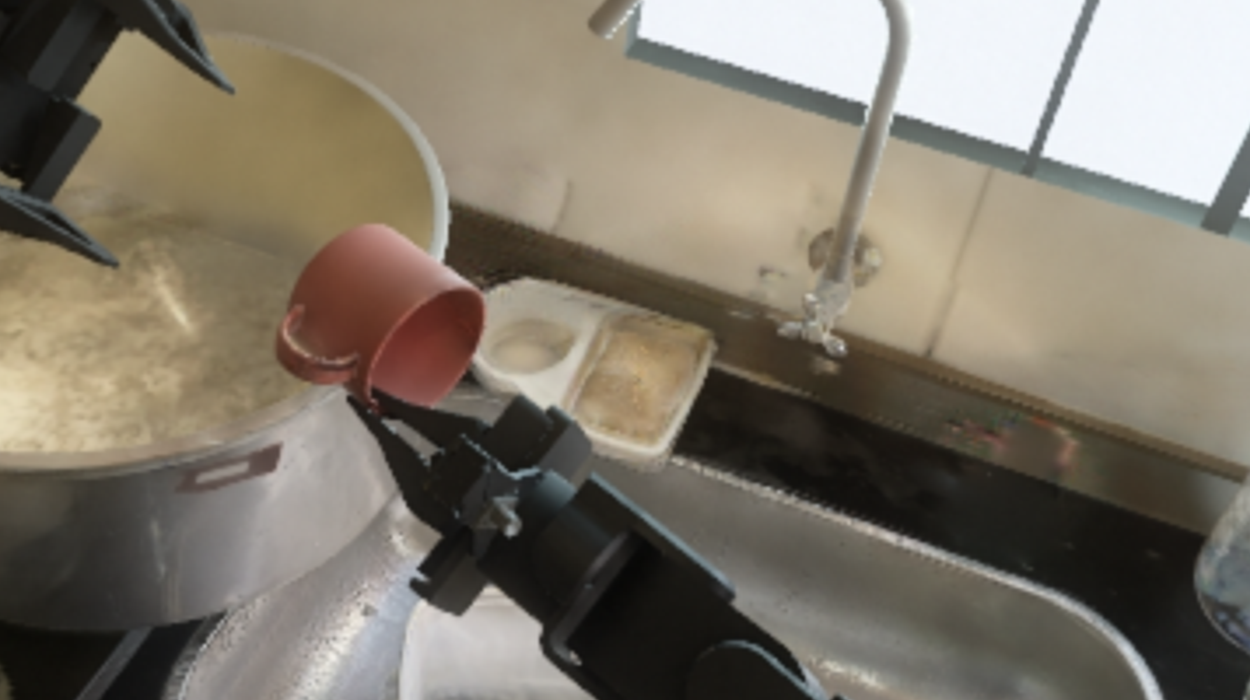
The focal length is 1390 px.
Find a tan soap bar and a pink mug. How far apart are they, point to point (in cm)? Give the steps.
Tan soap bar: at (639, 365), depth ≈ 103.3 cm
Pink mug: at (358, 330), depth ≈ 64.6 cm
Offset in the image plane ≈ 14.2 cm
Depth offset = 103.3 - 64.6 = 38.7 cm
Distance = sqrt(offset in the image plane^2 + depth offset^2) = sqrt(14.2^2 + 38.7^2) = 41.2 cm
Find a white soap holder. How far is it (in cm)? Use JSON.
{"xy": [512, 358], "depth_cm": 105.1}
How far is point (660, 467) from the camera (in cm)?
98.2
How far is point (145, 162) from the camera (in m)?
1.050
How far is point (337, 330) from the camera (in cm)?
65.2
